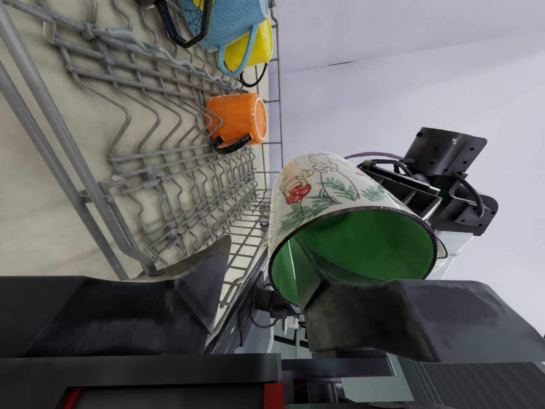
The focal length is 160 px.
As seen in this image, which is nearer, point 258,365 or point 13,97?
point 258,365

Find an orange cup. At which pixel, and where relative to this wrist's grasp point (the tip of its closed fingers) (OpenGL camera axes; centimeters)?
[246,110], offset (-3.1, 17.4, -12.1)

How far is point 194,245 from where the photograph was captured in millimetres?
267

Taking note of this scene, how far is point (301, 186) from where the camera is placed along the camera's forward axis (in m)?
0.12

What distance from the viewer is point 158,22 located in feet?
0.66

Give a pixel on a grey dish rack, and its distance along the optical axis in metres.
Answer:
(46, 106), 0.071 metres

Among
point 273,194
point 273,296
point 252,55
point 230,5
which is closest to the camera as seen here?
point 273,194

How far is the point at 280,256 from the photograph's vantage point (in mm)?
150

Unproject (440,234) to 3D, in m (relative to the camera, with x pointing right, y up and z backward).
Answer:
(0.275, -0.050, -0.268)

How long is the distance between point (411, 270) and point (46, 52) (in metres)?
0.31

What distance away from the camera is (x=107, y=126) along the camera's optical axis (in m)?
0.16

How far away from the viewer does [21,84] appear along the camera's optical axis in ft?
0.37

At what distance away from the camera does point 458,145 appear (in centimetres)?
21.1

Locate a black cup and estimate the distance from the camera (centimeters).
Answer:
(157,4), 17.1 centimeters

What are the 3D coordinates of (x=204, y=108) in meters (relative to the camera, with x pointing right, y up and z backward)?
(-0.108, 0.152, -0.258)

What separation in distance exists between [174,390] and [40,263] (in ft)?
0.63

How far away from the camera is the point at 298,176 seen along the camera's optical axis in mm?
132

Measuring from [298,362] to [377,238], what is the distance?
0.416 ft

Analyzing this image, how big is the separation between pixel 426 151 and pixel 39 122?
40.0cm

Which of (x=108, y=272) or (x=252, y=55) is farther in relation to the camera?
(x=252, y=55)
